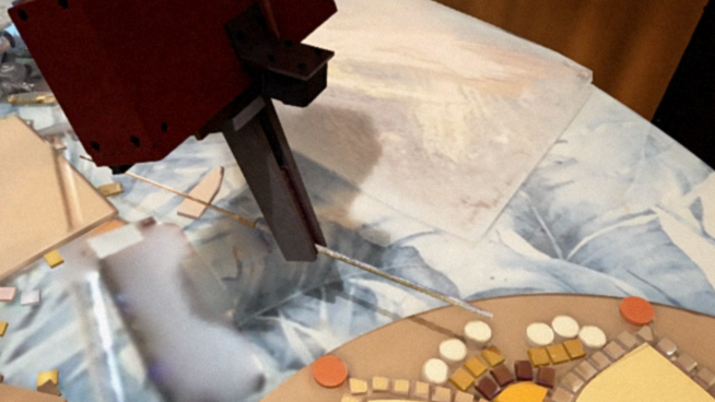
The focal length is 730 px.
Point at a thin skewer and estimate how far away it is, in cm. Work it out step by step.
Location: (335, 256)
Edges: (315, 247), (493, 316)
Apparent size = √((493 − 315)² + (316 − 247)²) = 191 px
Actual size ≈ 10.1 cm
Distance from the camera = focal length × actual size / apparent size = 730 × 10.1 / 191 = 38.6 cm
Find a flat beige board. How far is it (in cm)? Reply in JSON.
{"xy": [13, 185], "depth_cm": 49.5}
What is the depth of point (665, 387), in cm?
38.6
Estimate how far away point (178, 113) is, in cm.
30.3
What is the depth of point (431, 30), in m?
0.620
